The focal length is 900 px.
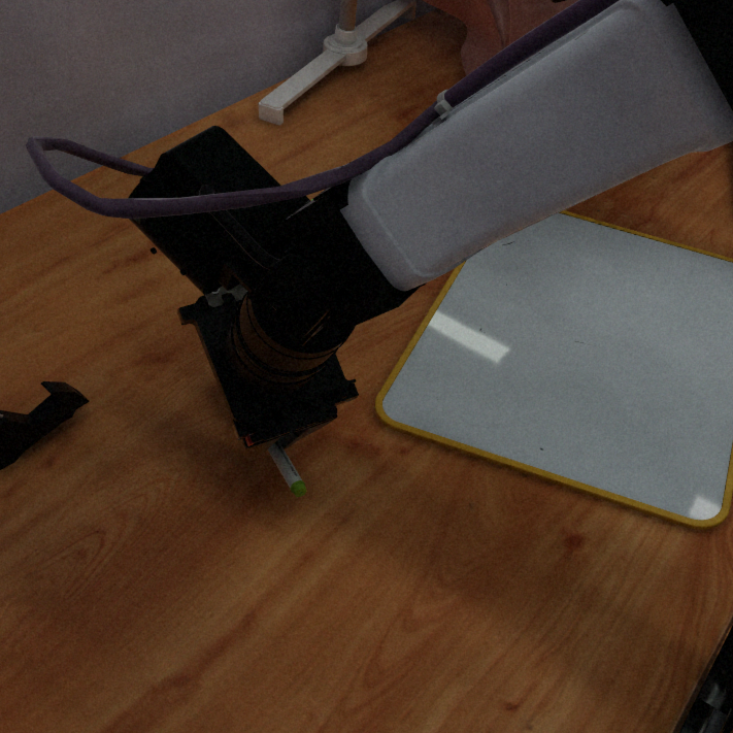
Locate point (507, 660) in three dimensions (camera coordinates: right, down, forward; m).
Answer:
(0.089, 0.184, 0.558)

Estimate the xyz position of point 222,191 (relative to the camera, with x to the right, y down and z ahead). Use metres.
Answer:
(-0.069, -0.086, 0.454)

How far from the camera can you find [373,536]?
24.56 inches

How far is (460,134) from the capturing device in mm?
337

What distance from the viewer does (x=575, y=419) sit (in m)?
0.70

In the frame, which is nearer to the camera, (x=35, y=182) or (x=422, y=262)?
(x=422, y=262)

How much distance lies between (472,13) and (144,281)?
0.55 metres

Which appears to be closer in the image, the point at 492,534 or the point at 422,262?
the point at 422,262

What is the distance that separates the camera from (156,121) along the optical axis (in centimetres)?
99.2

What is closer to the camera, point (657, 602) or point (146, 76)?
point (657, 602)

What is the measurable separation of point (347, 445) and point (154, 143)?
18.34 inches

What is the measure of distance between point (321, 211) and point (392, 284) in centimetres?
4.3

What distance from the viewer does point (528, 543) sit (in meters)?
0.62

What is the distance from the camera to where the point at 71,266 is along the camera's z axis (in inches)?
32.54

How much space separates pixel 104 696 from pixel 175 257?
10.21 inches

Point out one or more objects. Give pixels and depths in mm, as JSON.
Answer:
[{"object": "clothes rack", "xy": [354, 41], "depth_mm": 1110}, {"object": "whiteboard", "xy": [646, 357], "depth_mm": 756}]

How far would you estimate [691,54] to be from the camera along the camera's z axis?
258 millimetres

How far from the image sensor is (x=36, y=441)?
66.9cm
